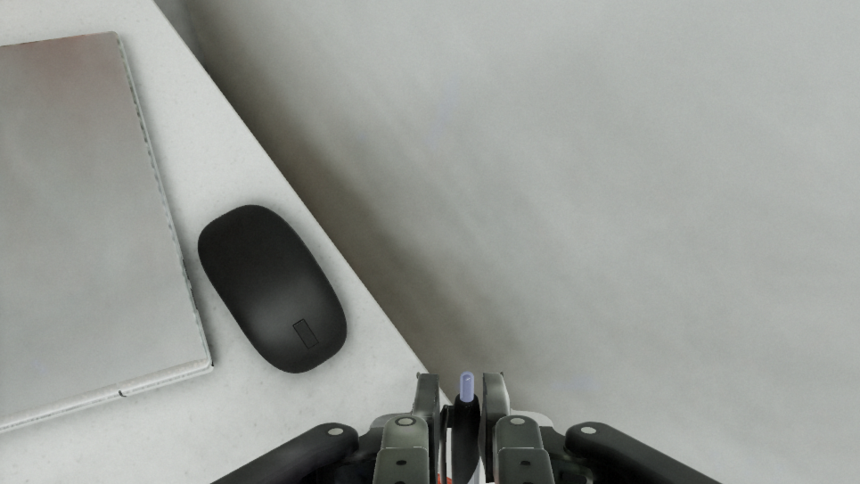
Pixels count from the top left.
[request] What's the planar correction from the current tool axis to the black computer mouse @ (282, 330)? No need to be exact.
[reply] The alignment correction needed for the black computer mouse @ (282, 330) in the tool frame is 0.11 m to the left and 0.02 m down.
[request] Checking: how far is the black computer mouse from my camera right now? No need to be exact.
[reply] About 0.36 m from the camera.
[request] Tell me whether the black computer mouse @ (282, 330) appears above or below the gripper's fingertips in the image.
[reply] In the image, the black computer mouse @ (282, 330) is above the gripper's fingertips.
